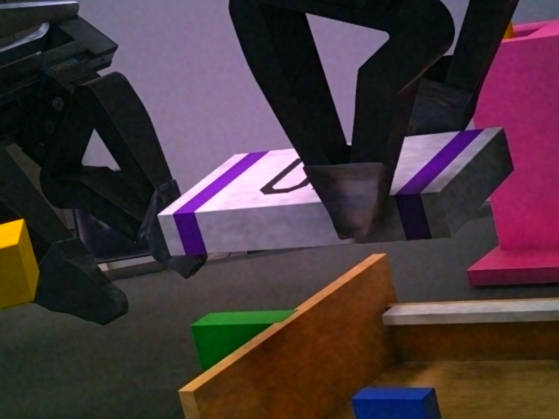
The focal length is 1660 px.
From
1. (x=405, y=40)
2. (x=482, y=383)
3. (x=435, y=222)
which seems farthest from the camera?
(x=482, y=383)

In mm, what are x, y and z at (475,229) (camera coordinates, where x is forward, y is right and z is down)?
(752, 89, 9)

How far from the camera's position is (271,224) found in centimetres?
48.2

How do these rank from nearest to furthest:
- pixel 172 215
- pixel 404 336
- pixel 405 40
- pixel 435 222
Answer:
pixel 405 40
pixel 435 222
pixel 172 215
pixel 404 336

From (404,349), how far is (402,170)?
0.430 ft

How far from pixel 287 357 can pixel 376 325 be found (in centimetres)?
5.6

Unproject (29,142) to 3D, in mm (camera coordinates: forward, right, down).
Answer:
(628, -95, -26)

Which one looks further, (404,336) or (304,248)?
(304,248)

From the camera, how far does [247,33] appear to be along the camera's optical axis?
0.428 metres

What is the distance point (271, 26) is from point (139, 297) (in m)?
0.365

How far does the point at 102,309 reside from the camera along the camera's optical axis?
1.825 feet

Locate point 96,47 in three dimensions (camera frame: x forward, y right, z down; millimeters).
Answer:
(642, -71, -63)

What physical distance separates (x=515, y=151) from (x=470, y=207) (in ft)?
0.661

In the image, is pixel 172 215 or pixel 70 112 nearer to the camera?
pixel 172 215

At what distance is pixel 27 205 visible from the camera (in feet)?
1.805

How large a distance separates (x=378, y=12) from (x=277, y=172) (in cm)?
11.2

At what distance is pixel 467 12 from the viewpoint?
48.6 centimetres

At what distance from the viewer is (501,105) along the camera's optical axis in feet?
2.157

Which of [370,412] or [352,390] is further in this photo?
[352,390]

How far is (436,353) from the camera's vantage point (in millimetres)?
584

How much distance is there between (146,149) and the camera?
60.3 centimetres

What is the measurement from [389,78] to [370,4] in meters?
0.021

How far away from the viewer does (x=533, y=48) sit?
64.2 centimetres
